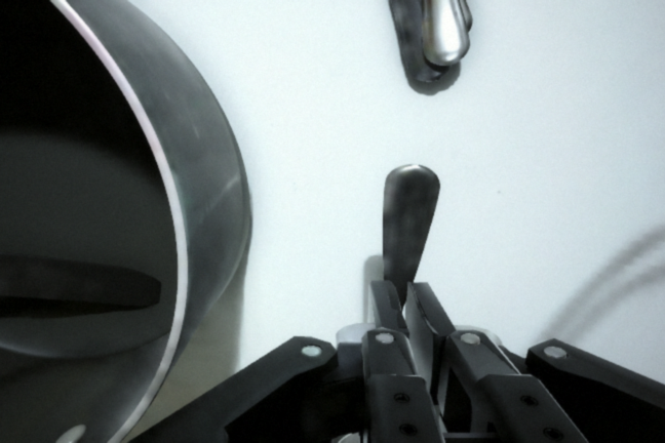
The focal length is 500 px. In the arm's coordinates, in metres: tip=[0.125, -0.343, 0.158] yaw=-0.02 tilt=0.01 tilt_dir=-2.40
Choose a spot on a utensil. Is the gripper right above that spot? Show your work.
Utensil: pixel (72, 277)
Spot straight below the gripper: (372, 233)
Error right in the picture: about -0.131 m
Error up in the picture: about -0.011 m
Picture right, in the arm's axes = (cos(yaw), sin(yaw)) = (cos(-0.02), sin(-0.02)) = (1.000, -0.020)
Picture up, in the arm's axes = (-sin(yaw), cos(yaw)) = (0.020, 1.000)
Move = error right * picture right + error up * picture up = -0.131 * (1.000, -0.020) + (-0.011) * (0.020, 1.000) = (-0.131, -0.008) m
New position = tip + move = (0.125, -0.343) + (-0.131, -0.008) = (-0.006, -0.351) m
Distance to move = sqrt((-0.131)^2 + (-0.008)^2) = 0.131 m
Lined up (within 0.02 m)? 0.131 >= 0.02, so no
